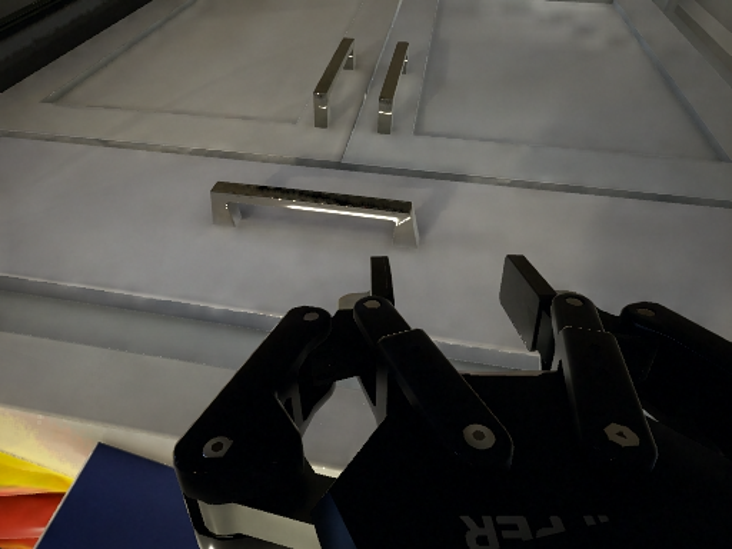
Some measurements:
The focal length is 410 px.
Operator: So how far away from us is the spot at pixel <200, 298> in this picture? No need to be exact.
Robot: 0.26 m
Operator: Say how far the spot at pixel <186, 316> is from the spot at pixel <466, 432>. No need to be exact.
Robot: 0.23 m
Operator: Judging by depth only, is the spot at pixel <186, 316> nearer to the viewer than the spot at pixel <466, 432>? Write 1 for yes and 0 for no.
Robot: 0
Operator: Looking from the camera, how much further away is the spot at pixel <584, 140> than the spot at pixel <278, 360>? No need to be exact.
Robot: 0.29 m
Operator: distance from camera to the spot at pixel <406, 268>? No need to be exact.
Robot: 0.27 m
